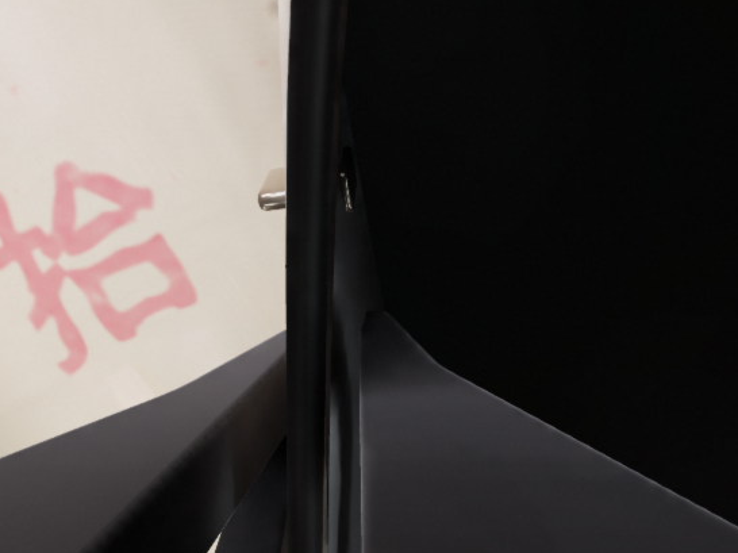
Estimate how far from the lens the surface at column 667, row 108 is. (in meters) 0.171 m
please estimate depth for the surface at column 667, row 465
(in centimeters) 21.7 cm
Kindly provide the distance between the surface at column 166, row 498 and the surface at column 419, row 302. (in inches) 5.9 in
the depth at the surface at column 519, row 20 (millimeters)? 164 mm
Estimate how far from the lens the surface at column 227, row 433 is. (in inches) 2.6 in
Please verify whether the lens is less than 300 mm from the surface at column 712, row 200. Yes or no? Yes
